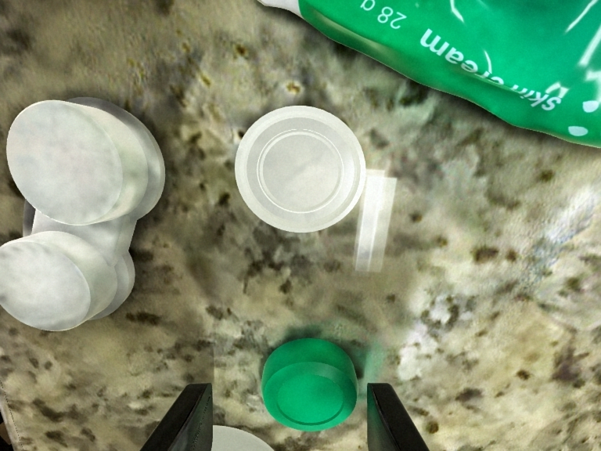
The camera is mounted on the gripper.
**How far is the fingertip position from the surface at (113,395), in mm? Tell me briefly.**
Close to 67 mm.

**image from the wrist: is it up or down to get on the surface at (442,431)
Tell me briefly.**
Looks like down.

**Where does the surface at (110,372) lie vertically with respect to the gripper's line of approach, according to the wrist camera, in mm? Tell me briefly.**
It's 4 mm up.

